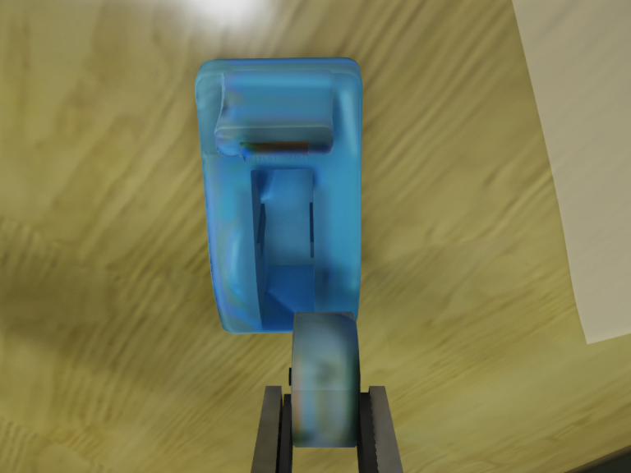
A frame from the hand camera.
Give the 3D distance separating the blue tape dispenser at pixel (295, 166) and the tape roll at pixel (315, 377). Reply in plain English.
The real-world distance between the blue tape dispenser at pixel (295, 166) and the tape roll at pixel (315, 377) is approximately 2.7 inches.
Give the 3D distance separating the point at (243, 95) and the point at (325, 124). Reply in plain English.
The real-world distance between the point at (243, 95) and the point at (325, 124) is approximately 1.1 inches.
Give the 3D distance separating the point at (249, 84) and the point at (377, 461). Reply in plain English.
The real-world distance between the point at (249, 84) and the point at (377, 461) is approximately 4.2 inches.
